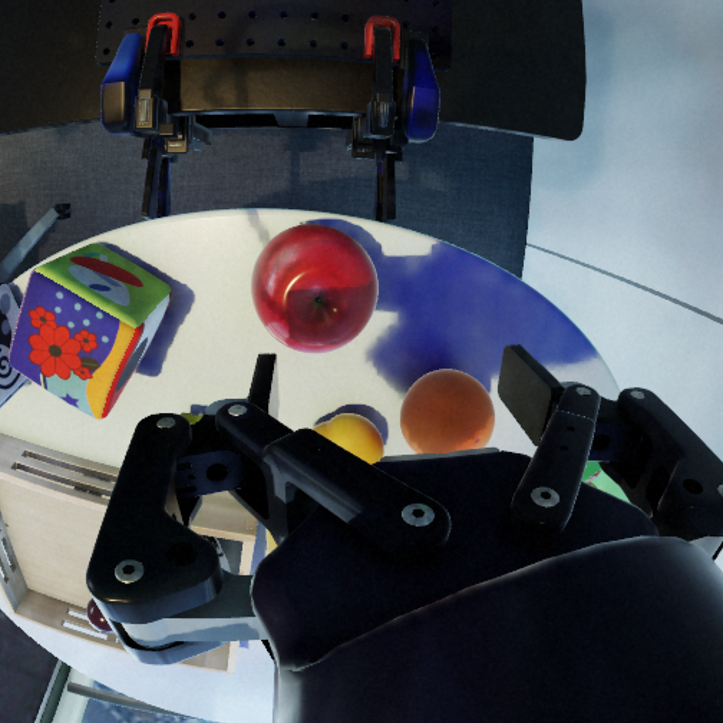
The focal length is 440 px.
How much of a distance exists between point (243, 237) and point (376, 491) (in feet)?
0.798

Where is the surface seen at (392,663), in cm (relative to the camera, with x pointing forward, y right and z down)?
(3.8, 0.4, 3.2)

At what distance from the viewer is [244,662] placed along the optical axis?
1.655 ft

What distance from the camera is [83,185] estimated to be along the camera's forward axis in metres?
1.127

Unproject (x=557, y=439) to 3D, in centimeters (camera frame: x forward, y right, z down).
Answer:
(9.4, 4.5, 1.9)

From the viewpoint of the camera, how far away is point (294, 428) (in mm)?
348

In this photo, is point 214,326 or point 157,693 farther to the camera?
point 157,693

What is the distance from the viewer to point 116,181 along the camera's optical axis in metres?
1.143

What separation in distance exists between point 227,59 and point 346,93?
10.5cm

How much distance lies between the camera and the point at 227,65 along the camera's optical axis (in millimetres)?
285

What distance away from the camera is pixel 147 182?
34.8 centimetres

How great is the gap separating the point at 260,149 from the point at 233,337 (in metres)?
1.083

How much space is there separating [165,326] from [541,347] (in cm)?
30.0

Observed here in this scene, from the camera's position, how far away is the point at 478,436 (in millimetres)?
289

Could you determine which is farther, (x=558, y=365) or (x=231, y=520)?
(x=558, y=365)

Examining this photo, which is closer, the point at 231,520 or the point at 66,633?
the point at 231,520

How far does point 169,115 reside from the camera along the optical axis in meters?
0.303
